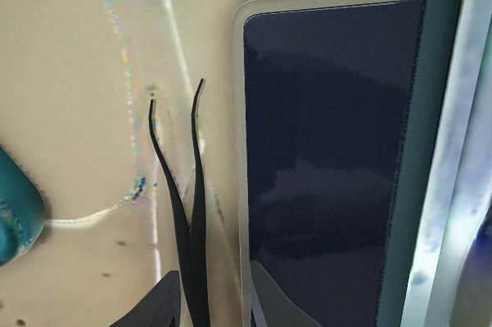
(1) Move the jaws to point at the spot at pixel (341, 60): how far each way in mm? Reply in plain English.
Solution: Roughly 40mm to the right and 64mm up.
(2) Move the jaws to point at the spot at pixel (455, 138): how far each way in mm? Reply in plain English.
Solution: Roughly 74mm to the right and 43mm up.
(3) From the TCP, which is closer: the black tweezers or the spot at pixel (459, 226)? Reply in plain English.
Solution: My pick is the black tweezers.
